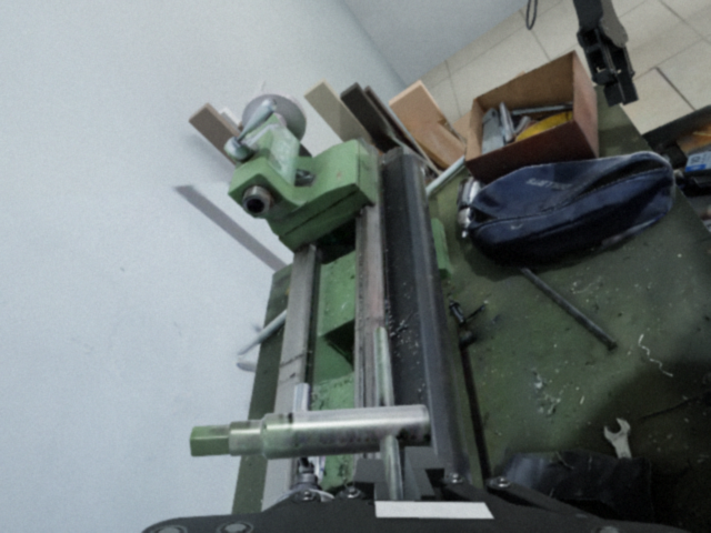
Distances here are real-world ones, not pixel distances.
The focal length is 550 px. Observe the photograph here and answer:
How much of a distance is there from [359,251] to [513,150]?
0.264 m

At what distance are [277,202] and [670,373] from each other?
0.406m

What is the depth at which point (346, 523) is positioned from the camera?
0.301ft

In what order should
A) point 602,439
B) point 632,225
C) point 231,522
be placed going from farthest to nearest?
1. point 632,225
2. point 602,439
3. point 231,522

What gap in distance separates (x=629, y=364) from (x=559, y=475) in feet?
0.404

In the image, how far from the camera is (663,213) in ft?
1.925

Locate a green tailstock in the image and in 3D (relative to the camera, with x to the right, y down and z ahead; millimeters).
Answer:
(343, 187), at (-13, -88, 611)

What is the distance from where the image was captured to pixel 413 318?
50.9 cm

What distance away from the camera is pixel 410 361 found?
0.479 metres

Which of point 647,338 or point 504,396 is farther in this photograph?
point 504,396

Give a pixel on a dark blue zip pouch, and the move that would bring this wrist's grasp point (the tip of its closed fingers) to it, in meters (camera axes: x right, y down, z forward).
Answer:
(567, 210), offset (0.223, -0.121, 0.454)

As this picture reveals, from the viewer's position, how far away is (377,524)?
0.092m

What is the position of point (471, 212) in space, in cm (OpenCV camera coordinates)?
(15.7, -7.3, 74.5)

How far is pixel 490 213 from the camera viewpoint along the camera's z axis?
69.5cm

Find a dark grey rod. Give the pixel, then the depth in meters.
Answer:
[561,299], 0.600 meters

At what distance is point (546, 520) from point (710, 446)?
17.07 inches

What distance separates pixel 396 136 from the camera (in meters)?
1.131

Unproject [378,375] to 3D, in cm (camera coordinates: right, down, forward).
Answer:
(0.8, 4.0, 20.4)

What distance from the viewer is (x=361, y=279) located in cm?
56.2

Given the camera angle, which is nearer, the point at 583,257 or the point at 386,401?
the point at 386,401
